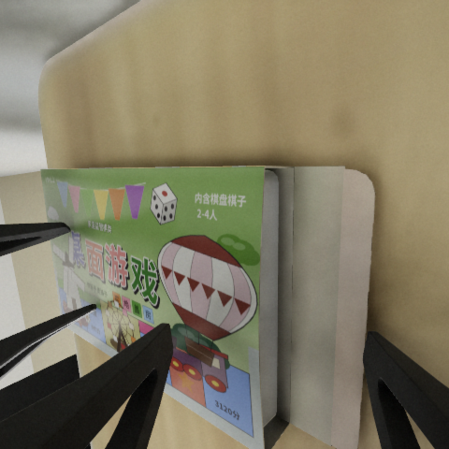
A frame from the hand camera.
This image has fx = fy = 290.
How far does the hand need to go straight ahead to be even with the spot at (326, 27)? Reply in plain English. The spot at (326, 27) lies ahead of the gripper tips, along the gripper axis, by 4.1 cm.
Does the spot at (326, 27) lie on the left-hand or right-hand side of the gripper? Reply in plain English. The side of the gripper that the spot at (326, 27) is on is the right.
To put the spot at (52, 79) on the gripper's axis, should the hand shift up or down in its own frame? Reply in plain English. To aim directly at the spot at (52, 79), the end effector must shift, in its own frame, up.
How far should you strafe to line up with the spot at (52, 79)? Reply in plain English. For the fingers to line up with the spot at (52, 79), the hand should shift 16.5 cm left.
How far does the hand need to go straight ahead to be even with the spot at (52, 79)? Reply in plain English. Along the gripper's pointing direction, the spot at (52, 79) lies ahead of the fingertips by 15.6 cm.
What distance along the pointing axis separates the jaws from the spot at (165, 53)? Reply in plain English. Measured along the approach axis, the fingertips are short of the spot at (165, 53) by 8.8 cm.
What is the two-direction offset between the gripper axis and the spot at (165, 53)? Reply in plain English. The sideways and vertical offset from the gripper's axis to the spot at (165, 53) is 5.5 cm left and 10.1 cm up.
